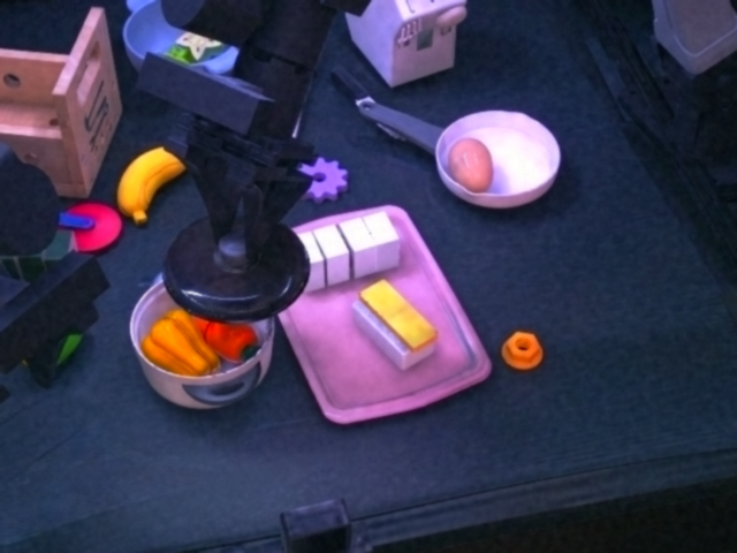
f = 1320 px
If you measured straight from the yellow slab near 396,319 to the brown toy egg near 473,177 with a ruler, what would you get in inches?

7.4 inches

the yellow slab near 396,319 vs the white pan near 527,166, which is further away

the white pan

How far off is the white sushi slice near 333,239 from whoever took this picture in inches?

45.4 inches

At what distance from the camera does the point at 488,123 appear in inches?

50.5 inches

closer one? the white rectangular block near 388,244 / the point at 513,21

the white rectangular block near 388,244

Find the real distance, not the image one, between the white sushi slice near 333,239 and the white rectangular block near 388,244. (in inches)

1.9 inches

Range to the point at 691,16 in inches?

43.3 inches

